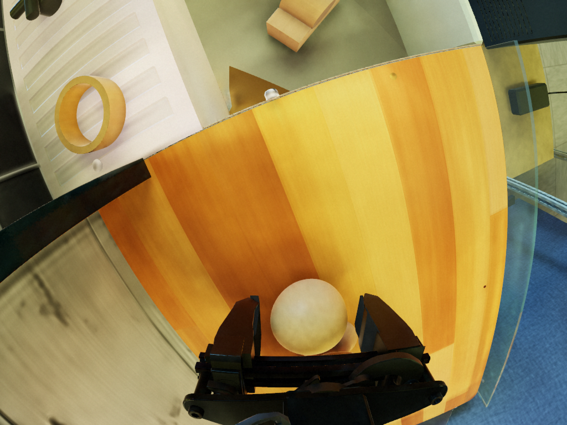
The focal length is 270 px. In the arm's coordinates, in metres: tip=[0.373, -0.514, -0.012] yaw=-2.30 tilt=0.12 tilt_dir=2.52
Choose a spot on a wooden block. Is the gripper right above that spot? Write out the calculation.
Wooden block: pixel (295, 38)
Going straight down, the gripper lands at: (306, 294)
Gap right in the image ≈ -0.005 m
Gap up in the image ≈ 0.158 m
Image right, in the arm's axes = (cos(yaw), sin(yaw)) = (cos(-2.30), sin(-2.30)) = (-0.666, -0.746)
Image up, in the arm's axes = (-sin(yaw), cos(yaw)) = (0.746, -0.666)
Move = gap right × image right + gap up × image up = -0.005 × (-0.666, -0.746) + 0.158 × (0.746, -0.666) = (0.121, -0.101) m
Target = tip + move = (0.373, -0.514) + (0.121, -0.101) = (0.494, -0.615) m
Length of the move = √(0.121² + (-0.101)²) = 0.158 m
Lined up (within 0.02 m)? 0.158 ≥ 0.02, so no
